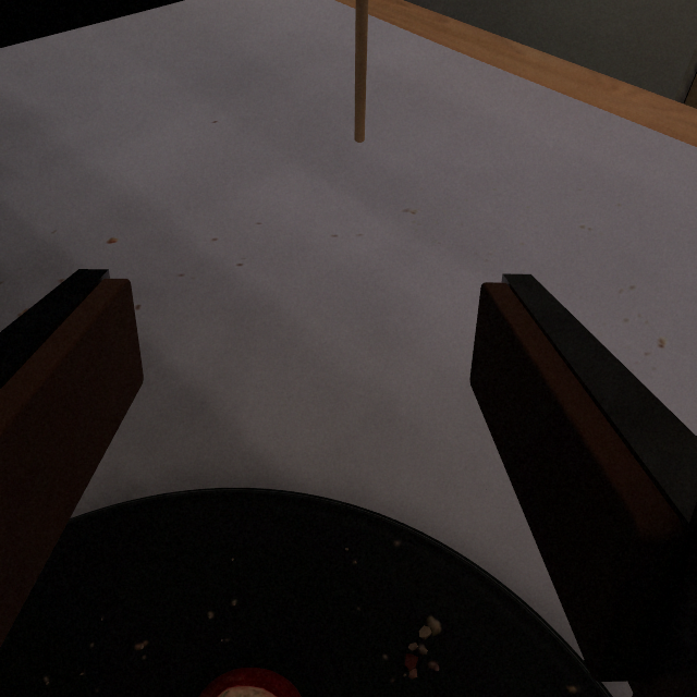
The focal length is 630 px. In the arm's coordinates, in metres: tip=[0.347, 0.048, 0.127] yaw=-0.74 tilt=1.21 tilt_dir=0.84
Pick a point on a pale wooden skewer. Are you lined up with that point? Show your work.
Pale wooden skewer: pixel (364, 28)
Going straight down, the gripper lands at: (318, 628)
Error right in the picture ≈ 0.010 m
Error up in the picture ≈ 0.086 m
Picture right, in the arm's axes = (cos(yaw), sin(yaw)) = (cos(-0.74), sin(-0.74)) = (0.738, -0.674)
Picture up, in the arm's axes = (-sin(yaw), cos(yaw)) = (0.674, 0.738)
Move = error right × picture right + error up × picture up = 0.010 × (0.738, -0.674) + 0.086 × (0.674, 0.738) = (0.065, 0.057) m
New position = tip + move = (0.347, 0.048) + (0.065, 0.057) = (0.412, 0.105) m
Length of the move = √(0.065² + 0.057²) = 0.086 m
Lined up (within 0.02 m)? 0.086 ≥ 0.02, so no
